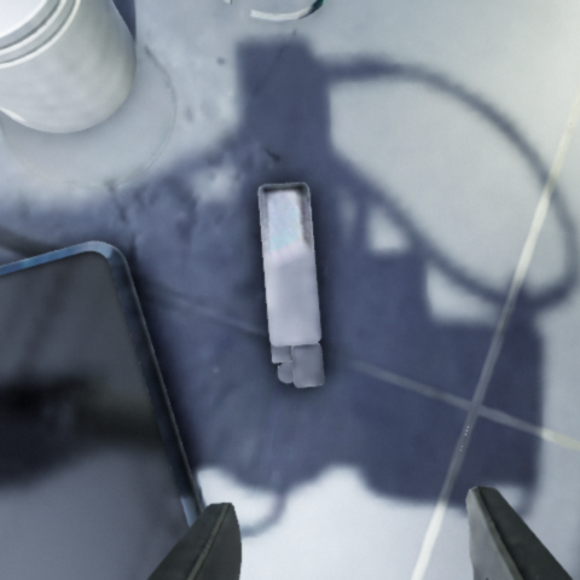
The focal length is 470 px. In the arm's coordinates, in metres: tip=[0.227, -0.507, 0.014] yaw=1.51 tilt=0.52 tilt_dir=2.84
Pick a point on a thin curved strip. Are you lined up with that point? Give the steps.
Thin curved strip: at (318, 4)
Spot straight below the gripper: (321, 413)
Offset right in the image ≈ 0.009 m
Offset up in the image ≈ 0.165 m
Image right, in the arm's axes = (cos(yaw), sin(yaw)) = (cos(1.51), sin(1.51)) = (0.061, 0.998)
Image up, in the arm's axes = (-sin(yaw), cos(yaw)) = (-0.998, 0.061)
Move = offset right × image right + offset up × image up = 0.009 × (0.061, 0.998) + 0.165 × (-0.998, 0.061) = (-0.164, 0.019) m
Target = tip + move = (0.227, -0.507) + (-0.164, 0.019) = (0.063, -0.488) m
Length of the move = √((-0.164)² + 0.019²) = 0.165 m
Lined up (within 0.02 m)? 0.165 ≥ 0.02, so no
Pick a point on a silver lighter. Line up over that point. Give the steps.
Silver lighter: at (284, 312)
Spot straight below the gripper: (321, 413)
Offset right in the image ≈ -0.011 m
Offset up in the image ≈ 0.040 m
Image right, in the arm's axes = (cos(yaw), sin(yaw)) = (cos(1.51), sin(1.51)) = (0.061, 0.998)
Image up, in the arm's axes = (-sin(yaw), cos(yaw)) = (-0.998, 0.061)
Move = offset right × image right + offset up × image up = -0.011 × (0.061, 0.998) + 0.040 × (-0.998, 0.061) = (-0.041, -0.009) m
Target = tip + move = (0.227, -0.507) + (-0.041, -0.009) = (0.186, -0.516) m
Length of the move = √((-0.041)² + (-0.009)²) = 0.042 m
Lined up to begin with (within 0.02 m)? 0.042 ≥ 0.02, so no
